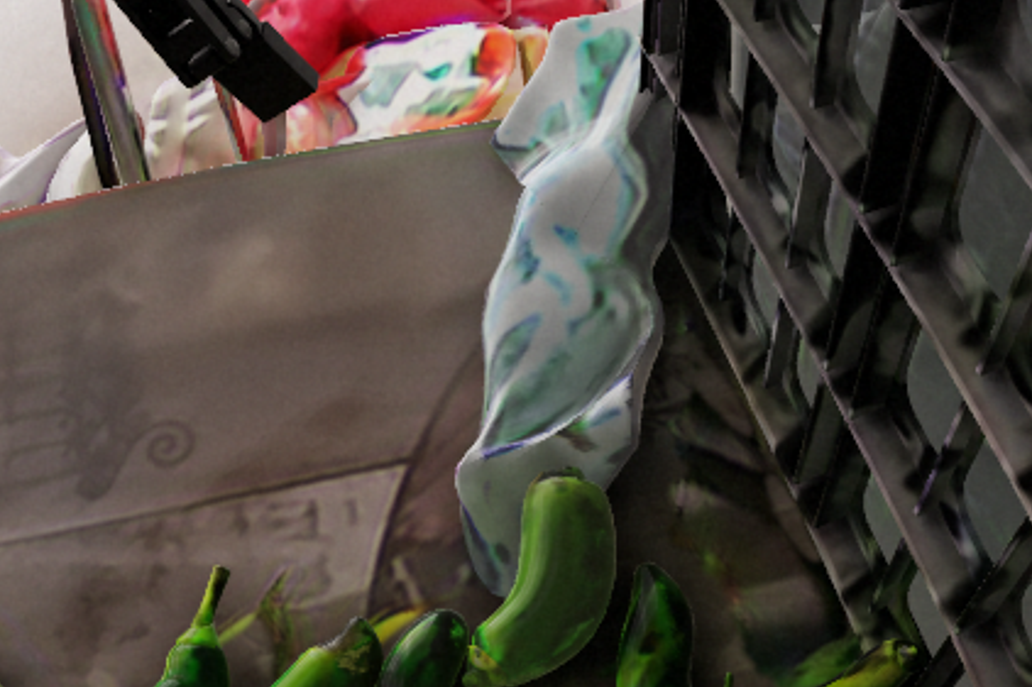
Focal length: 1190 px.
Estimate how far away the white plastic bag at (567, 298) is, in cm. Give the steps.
Actual size ≈ 5.7 cm
Endpoints: (486, 290), (662, 308)
Size in the image = √((662 − 486)² + (308 − 290)²) = 177 px
Distance from the camera = focal length × actual size / size in the image = 1190 × 5.7 / 177 = 38.3 cm
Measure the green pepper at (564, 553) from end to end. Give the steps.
Actual size ≈ 5.9 cm
Endpoints: (517, 684), (591, 482)
Size in the image = √((591 − 517)² + (684 − 482)²) = 215 px
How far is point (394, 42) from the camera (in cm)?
147.5
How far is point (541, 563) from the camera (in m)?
0.307
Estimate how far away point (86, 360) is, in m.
0.372
